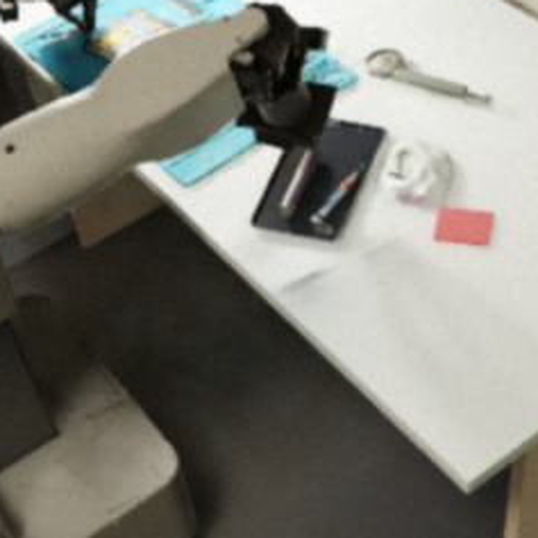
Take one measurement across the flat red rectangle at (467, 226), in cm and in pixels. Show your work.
True size: about 6.4 cm
Edge pixels: (436, 223), (492, 229)
Size in pixels = sqrt((492 - 436)^2 + (229 - 223)^2) = 56 px
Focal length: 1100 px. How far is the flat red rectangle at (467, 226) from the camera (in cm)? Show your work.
Distance = focal length * true size / size in pixels = 1100 * 6.4 / 56 = 125.7 cm
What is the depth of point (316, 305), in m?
1.21
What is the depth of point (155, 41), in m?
1.09
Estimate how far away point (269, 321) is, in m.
2.17
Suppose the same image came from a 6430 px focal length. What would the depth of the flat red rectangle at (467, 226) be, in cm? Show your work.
Distance = focal length * true size / size in pixels = 6430 * 6.4 / 56 = 734.9 cm
